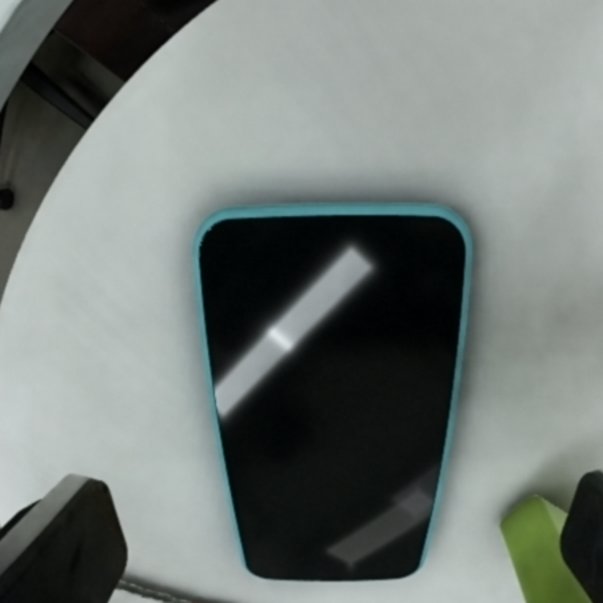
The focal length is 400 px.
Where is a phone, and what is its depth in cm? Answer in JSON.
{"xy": [324, 432], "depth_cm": 11.0}
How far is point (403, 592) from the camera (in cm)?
15.3
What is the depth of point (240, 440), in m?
0.111
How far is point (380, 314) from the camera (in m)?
0.099
